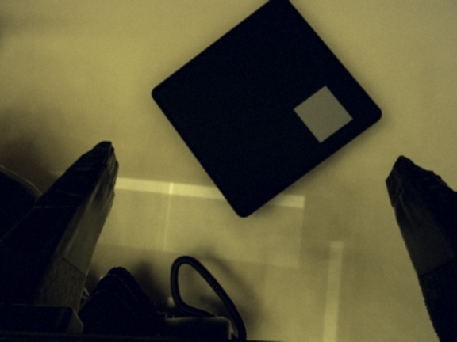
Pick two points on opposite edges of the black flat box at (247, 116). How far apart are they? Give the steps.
Real size ≈ 9.8 cm
Edge pixels: (195, 156), (334, 53)
Size in the image = √((334 - 195)² + (156 - 53)²) = 173 px
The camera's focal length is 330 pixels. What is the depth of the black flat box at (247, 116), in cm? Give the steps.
Distance from the camera = focal length × real size / size in the image = 330 × 9.8 / 173 = 18.7 cm
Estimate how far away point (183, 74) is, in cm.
19.5
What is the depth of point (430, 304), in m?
0.09
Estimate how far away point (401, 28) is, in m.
0.20
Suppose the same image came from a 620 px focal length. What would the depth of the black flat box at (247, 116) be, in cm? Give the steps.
Distance from the camera = focal length × real size / size in the image = 620 × 9.8 / 173 = 35.1 cm
